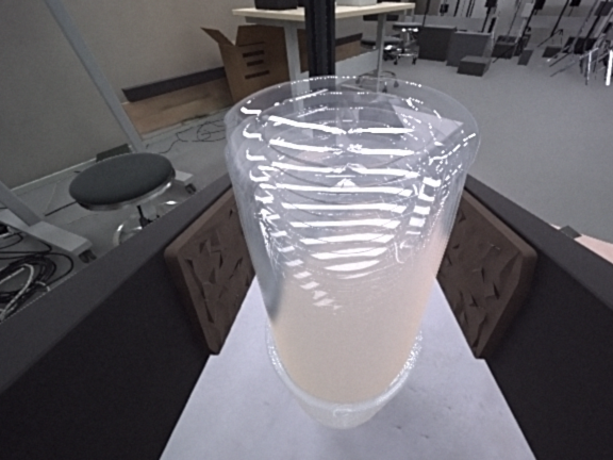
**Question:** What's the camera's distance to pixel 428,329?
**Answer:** 22.5 centimeters

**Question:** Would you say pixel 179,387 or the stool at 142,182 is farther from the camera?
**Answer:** the stool at 142,182

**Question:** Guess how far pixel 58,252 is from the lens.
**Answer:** 130.8 centimeters

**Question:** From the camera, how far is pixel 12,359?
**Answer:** 2.4 centimeters

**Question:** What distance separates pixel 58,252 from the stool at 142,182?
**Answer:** 73.4 centimeters

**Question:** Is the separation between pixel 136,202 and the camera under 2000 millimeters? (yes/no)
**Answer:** yes

